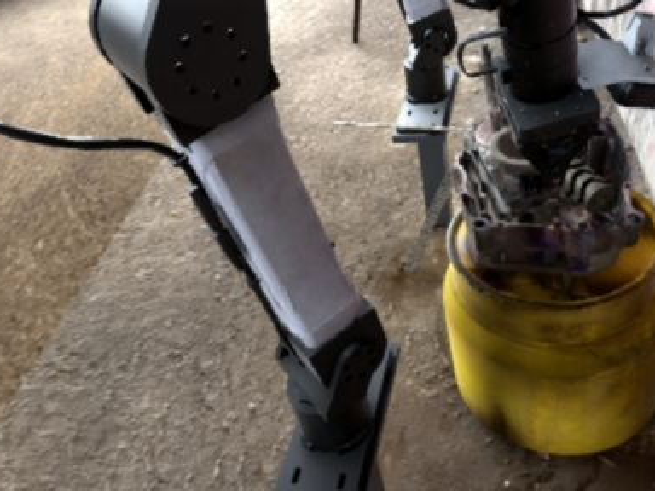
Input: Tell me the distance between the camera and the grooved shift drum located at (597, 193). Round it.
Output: 0.7 m
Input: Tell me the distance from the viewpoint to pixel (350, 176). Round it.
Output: 1.3 m
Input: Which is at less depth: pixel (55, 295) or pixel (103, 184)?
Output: pixel (55, 295)
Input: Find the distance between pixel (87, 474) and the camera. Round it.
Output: 0.9 m
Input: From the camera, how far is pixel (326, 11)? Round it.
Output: 2.1 m
